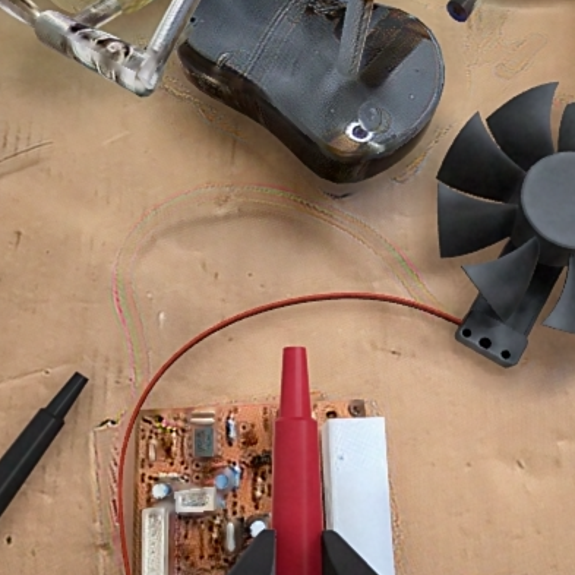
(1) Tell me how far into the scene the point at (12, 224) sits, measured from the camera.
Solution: 21.3 cm, roughly.
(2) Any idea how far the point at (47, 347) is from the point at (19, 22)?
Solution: Best guess: 13.3 cm.
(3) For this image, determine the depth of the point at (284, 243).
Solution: Close to 21.2 cm.
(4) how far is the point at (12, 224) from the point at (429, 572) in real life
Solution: approx 18.7 cm
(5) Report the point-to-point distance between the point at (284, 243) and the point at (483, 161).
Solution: The distance is about 7.4 cm.
